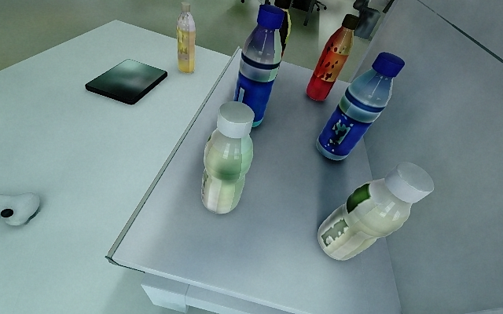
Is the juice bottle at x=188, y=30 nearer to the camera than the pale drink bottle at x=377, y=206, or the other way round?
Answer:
The pale drink bottle.
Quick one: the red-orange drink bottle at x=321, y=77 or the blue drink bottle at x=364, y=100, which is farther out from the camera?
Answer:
The red-orange drink bottle, I'd say.
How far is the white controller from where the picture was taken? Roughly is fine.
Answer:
I'd estimate 0.42 m.
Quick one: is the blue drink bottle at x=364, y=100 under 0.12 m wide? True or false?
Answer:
True
